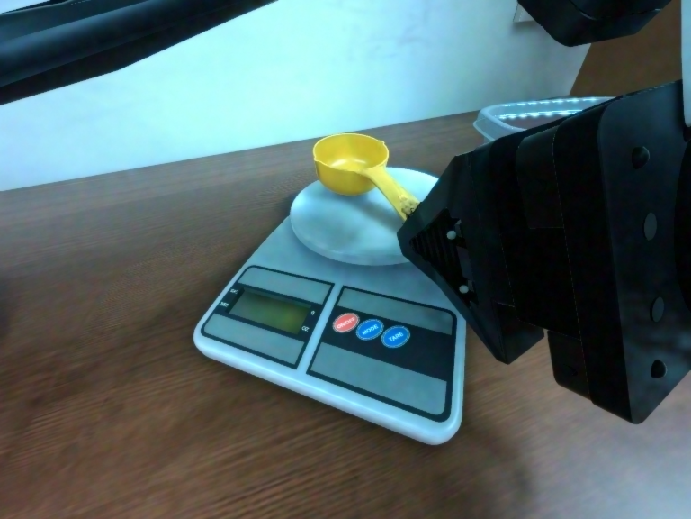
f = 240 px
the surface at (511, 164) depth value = 63 mm
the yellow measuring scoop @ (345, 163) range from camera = 240 mm
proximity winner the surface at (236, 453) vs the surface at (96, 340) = The surface at (236, 453)
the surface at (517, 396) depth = 122 mm
